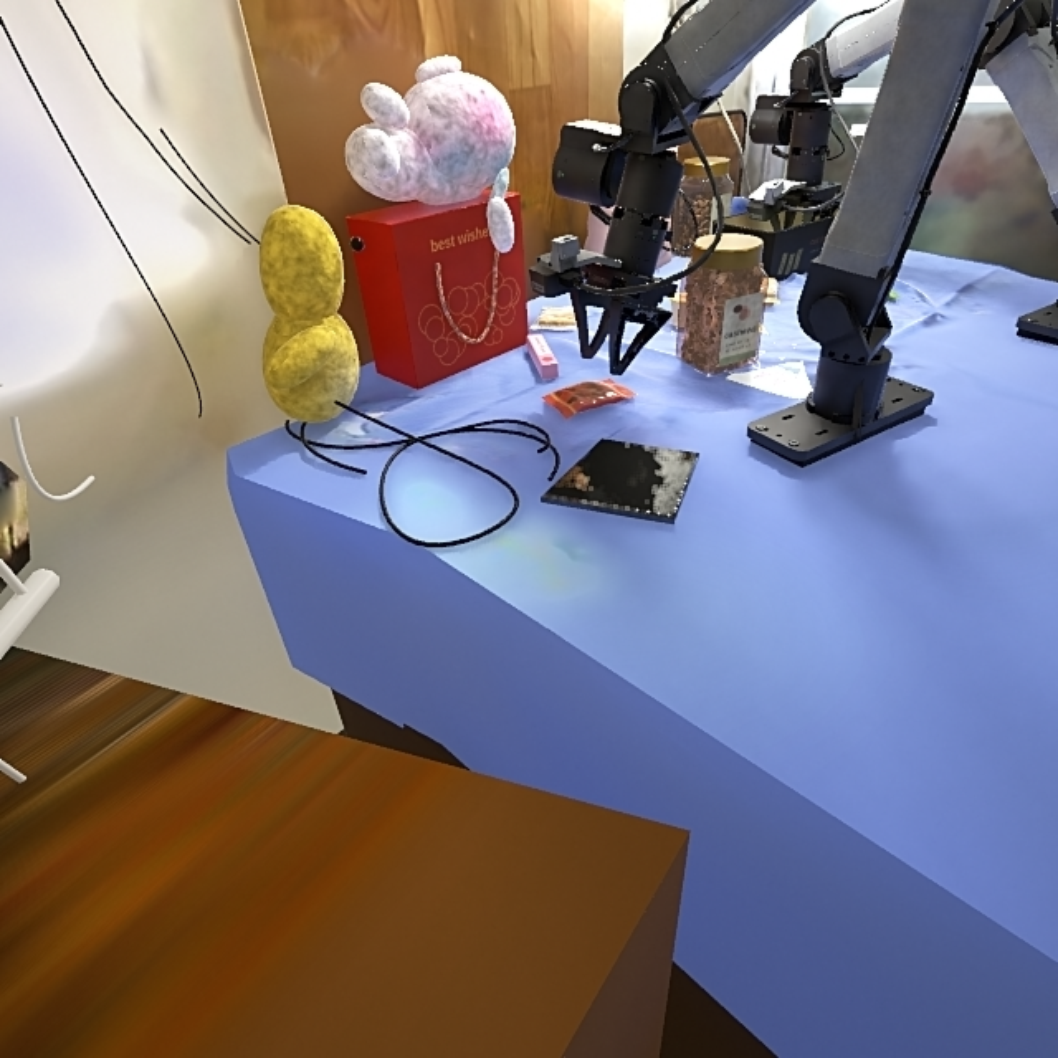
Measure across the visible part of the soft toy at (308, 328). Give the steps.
Actual size ≈ 21.1 cm
Opposite edges: (305, 208), (312, 423)
Size in pixels = sqrt((312 - 305)^2 + (423 - 208)^2) = 215 px
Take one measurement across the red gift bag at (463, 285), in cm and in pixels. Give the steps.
Actual size ≈ 21.0 cm
Opposite edges: (363, 305), (525, 273)
Size in pixels = sqrt((525 - 363)^2 + (305 - 273)^2) = 165 px
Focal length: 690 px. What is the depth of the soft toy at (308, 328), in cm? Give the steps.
Depth = focal length * actual size / size in pixels = 690 * 21.1 / 215 = 67.7 cm
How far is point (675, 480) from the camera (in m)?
0.610
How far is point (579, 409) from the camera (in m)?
0.739
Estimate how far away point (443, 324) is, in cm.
81.4
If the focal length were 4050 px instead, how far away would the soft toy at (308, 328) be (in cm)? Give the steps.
Depth = focal length * actual size / size in pixels = 4050 * 21.1 / 215 = 397.5 cm
